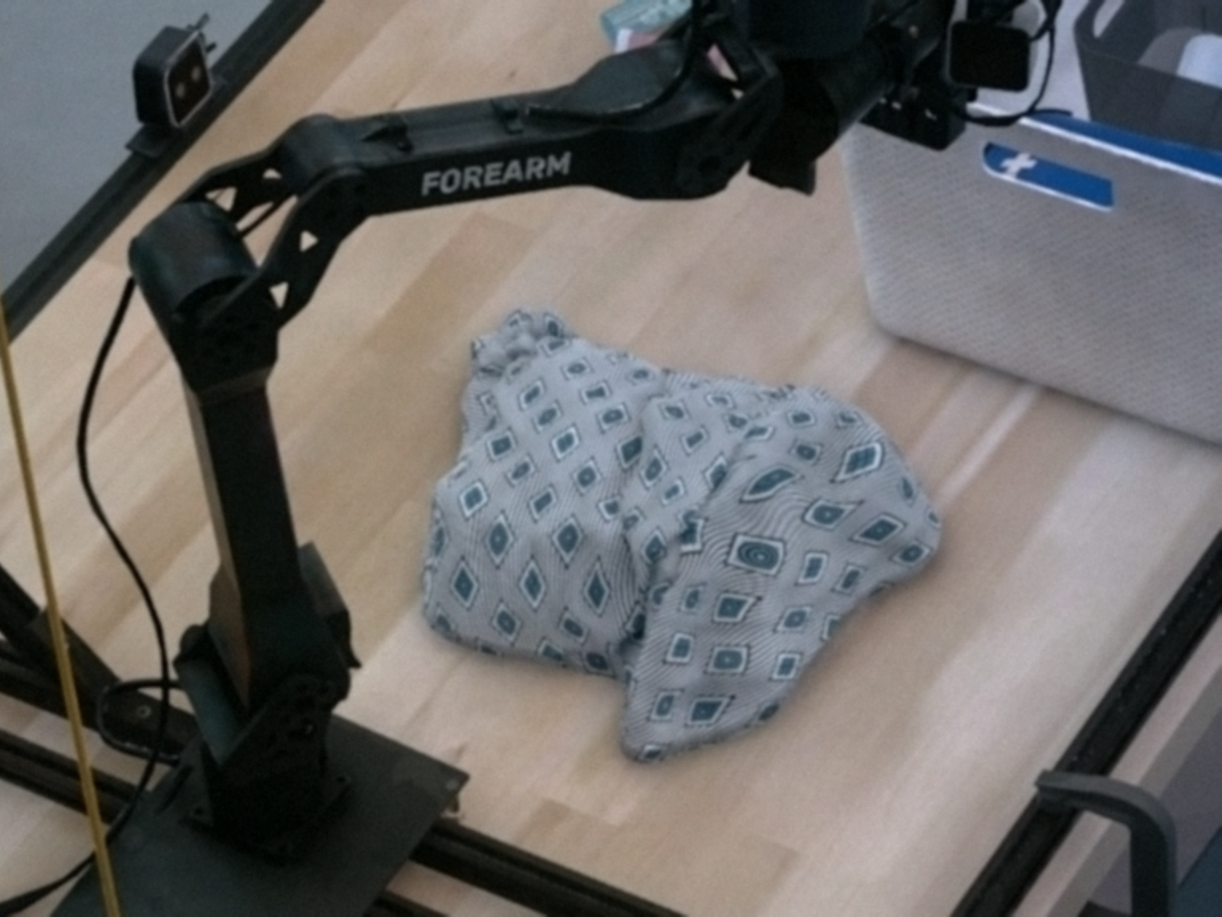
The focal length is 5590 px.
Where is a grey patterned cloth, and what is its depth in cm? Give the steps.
Location: (575, 519)
Edge pixels: (434, 487), (849, 611)
Apparent span = √((849 - 434)² + (611 - 487)²) = 433 px
True span ≈ 23.7 cm
Distance from the camera = focal length · true span / apparent span = 5590 · 23.7 / 433 = 306.0 cm
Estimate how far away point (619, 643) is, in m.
3.037
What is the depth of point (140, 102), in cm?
337.6
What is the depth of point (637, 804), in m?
2.976
